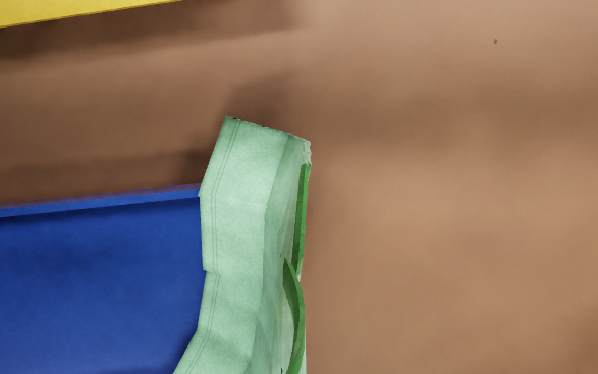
(1) From the viewpoint of this shot, is pixel <115, 178> under 0.4 m away?
Solution: nope
(2) Distance of pixel <44, 283> from the lens? Roughly is fine. Reply in plain English.
Solution: The estimated depth of pixel <44, 283> from the camera is 0.61 m.
(3) How far does pixel <170, 123> sit from pixel <115, 178>? Roughly is fine. Reply in plain English.
Solution: In the real scene, pixel <115, 178> and pixel <170, 123> are separated by 0.08 m, point to point.
(4) So how far away from us is pixel <548, 75> in this picture? Roughly is fine. Reply in plain English.
Solution: The camera sees pixel <548, 75> at a depth of 0.62 m.
(5) distance from pixel <226, 221> to pixel <40, 41>? Roughly is fine. Reply in plain English.
Solution: distance from pixel <226, 221> to pixel <40, 41> is roughly 0.25 m
